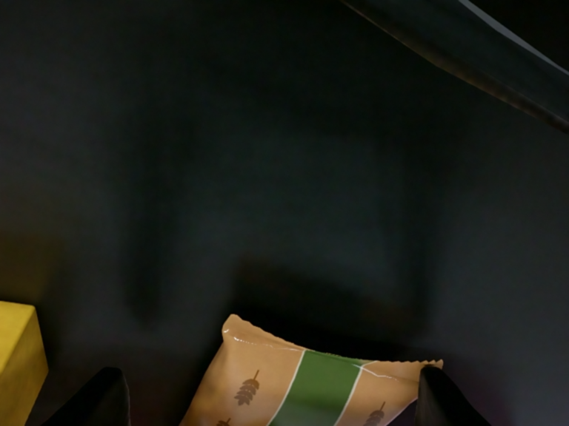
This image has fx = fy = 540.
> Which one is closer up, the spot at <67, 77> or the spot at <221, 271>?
The spot at <67, 77> is the nearer one.
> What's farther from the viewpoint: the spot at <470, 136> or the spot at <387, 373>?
I think the spot at <387, 373>.
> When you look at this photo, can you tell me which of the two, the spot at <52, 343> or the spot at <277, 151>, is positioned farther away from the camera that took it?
The spot at <52, 343> lies farther out.
